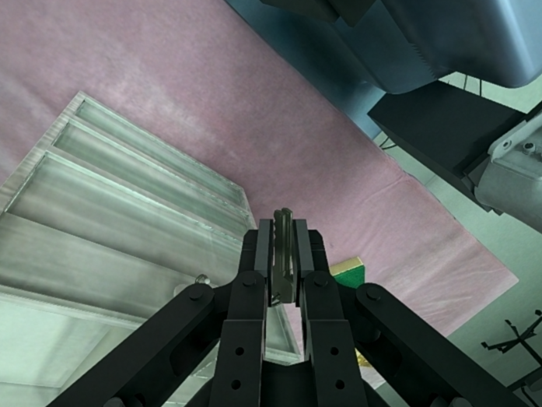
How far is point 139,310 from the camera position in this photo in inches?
6.72

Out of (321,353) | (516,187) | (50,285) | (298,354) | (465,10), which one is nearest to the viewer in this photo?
(321,353)

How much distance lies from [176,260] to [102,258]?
0.056 m

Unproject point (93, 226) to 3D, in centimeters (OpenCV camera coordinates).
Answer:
(-11.2, 1.4, 19.8)

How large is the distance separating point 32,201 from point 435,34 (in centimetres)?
53.4

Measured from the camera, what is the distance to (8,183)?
0.171 m

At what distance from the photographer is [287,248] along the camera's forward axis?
15.7 cm

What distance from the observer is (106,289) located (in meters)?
0.167

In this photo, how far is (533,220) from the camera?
0.464 metres

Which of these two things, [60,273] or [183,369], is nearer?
[183,369]

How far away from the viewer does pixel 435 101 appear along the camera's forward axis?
644 mm

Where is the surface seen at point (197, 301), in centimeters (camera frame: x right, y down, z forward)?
(-2.5, 3.4, 10.7)

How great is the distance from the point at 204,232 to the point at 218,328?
0.174 metres

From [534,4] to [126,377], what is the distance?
0.506 m

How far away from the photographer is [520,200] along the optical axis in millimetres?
472

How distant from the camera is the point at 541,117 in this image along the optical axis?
47.3 cm

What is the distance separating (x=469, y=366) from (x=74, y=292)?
0.167 meters

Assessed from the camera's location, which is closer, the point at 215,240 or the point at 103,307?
the point at 103,307

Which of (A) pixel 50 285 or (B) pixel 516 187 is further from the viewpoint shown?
(B) pixel 516 187

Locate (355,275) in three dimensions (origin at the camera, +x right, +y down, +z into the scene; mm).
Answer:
(155, 133, 561)

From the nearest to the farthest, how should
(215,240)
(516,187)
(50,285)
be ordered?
1. (50,285)
2. (215,240)
3. (516,187)

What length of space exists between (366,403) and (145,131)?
337 mm

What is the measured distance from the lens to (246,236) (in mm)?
145
